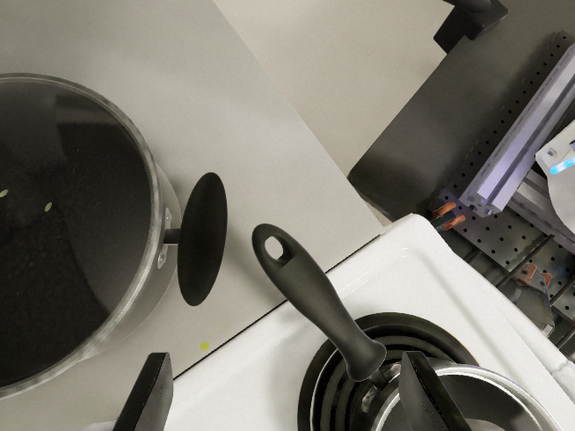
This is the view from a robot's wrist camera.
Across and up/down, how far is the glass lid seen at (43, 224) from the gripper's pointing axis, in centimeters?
left by 14.9 / up by 2.3
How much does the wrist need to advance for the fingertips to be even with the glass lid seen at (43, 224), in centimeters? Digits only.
8.1
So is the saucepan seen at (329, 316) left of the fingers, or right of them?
right
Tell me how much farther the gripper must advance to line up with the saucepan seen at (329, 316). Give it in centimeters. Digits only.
8.4
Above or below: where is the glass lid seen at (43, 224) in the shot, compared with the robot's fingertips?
Above
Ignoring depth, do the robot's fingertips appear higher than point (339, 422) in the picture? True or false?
True
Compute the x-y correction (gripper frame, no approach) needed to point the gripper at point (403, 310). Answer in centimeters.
right by 12.9 / down by 10.3
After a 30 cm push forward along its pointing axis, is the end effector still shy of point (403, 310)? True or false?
False
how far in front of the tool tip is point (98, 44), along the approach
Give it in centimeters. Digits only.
32.0
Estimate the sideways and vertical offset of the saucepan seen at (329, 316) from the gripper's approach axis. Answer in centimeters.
right by 3.6 / down by 4.6
